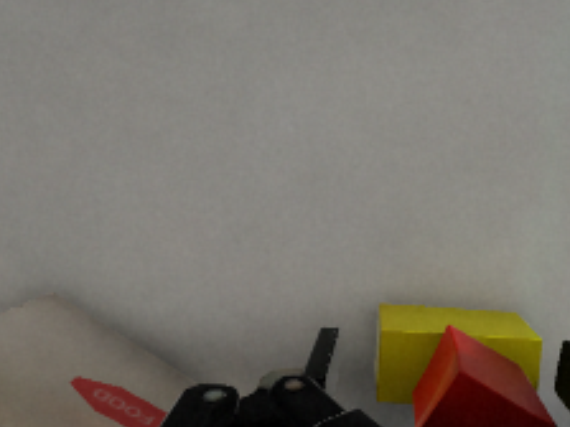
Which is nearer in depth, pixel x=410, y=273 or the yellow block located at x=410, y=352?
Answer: the yellow block located at x=410, y=352
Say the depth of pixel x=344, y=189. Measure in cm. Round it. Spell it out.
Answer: seventeen centimetres
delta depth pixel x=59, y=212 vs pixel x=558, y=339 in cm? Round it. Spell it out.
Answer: four centimetres
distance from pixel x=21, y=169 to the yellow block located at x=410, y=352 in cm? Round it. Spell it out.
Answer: seventeen centimetres
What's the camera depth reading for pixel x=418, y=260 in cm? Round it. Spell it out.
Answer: seventeen centimetres
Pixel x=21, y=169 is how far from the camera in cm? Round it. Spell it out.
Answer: twenty centimetres
